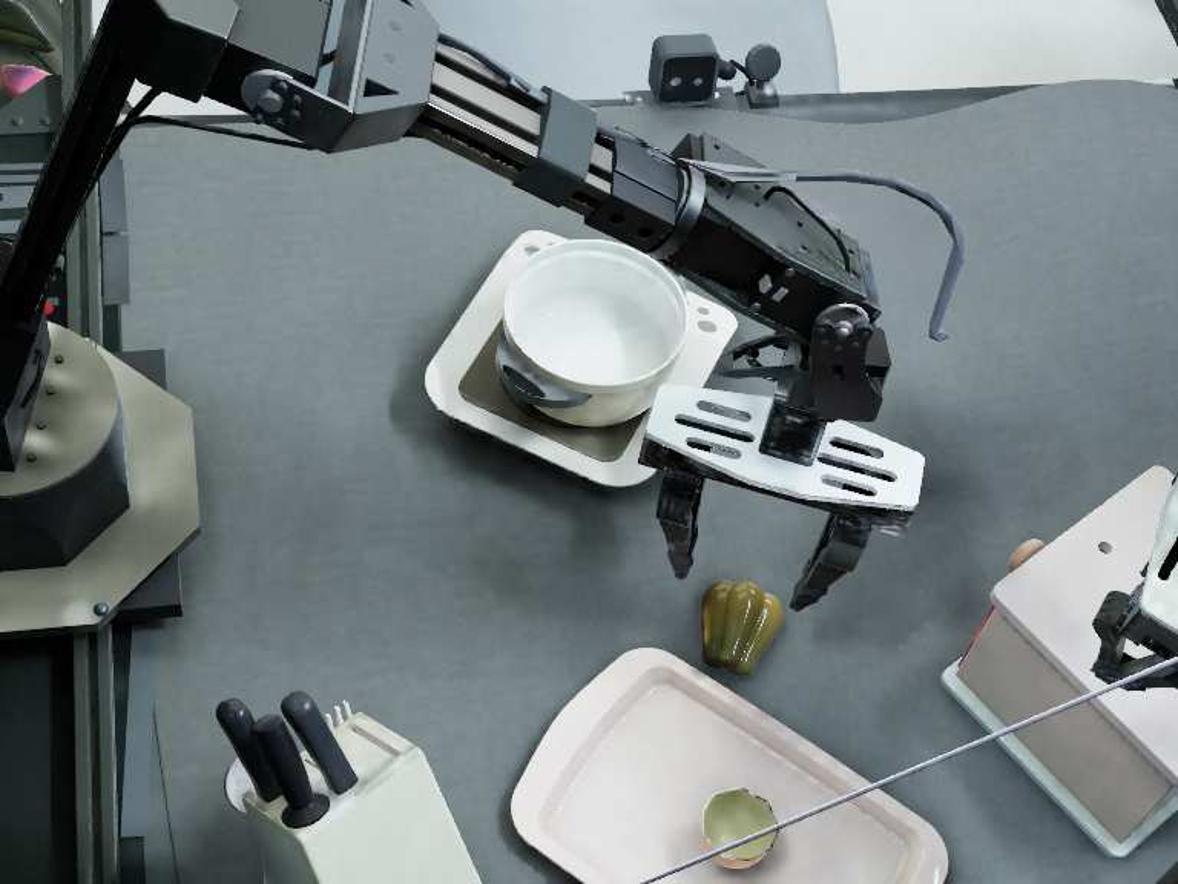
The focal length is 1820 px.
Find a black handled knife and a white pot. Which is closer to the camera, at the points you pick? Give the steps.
Black handled knife: at (302, 711), depth ≈ 85.1 cm
White pot: at (617, 332), depth ≈ 117.5 cm
Comparison: 85.1 < 117.5
Closer to the camera: black handled knife
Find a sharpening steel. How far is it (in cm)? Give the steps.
Location: (290, 778)
Edge pixels: (259, 718), (312, 823)
Apparent size = √((312 − 259)² + (823 − 718)²) = 118 px
Physical size ≈ 5.7 cm
Depth = focal length × physical size / apparent size = 1820 × 5.7 / 118 = 87.9 cm
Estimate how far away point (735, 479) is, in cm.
97.0
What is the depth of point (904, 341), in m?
1.249
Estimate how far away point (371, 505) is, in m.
1.125
